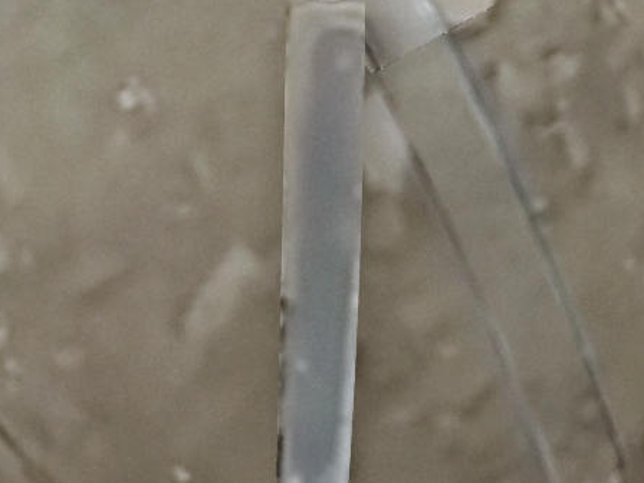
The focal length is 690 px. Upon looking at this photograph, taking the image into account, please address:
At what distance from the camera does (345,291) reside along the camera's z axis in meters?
0.102

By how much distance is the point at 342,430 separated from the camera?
104mm

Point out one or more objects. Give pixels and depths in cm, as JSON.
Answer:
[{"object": "grey blade", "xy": [322, 230], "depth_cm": 10.1}]

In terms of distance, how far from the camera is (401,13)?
10.0 centimetres

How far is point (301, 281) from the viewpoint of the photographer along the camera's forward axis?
102 millimetres

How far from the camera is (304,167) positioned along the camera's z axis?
0.328ft

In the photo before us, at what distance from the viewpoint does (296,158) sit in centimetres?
10.0

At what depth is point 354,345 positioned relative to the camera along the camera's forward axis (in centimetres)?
10.3

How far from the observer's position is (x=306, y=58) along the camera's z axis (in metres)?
0.098

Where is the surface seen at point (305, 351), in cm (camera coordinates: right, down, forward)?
(-0.2, 1.7, 10.3)

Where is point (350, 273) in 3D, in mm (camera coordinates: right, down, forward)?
(4, 5, 102)
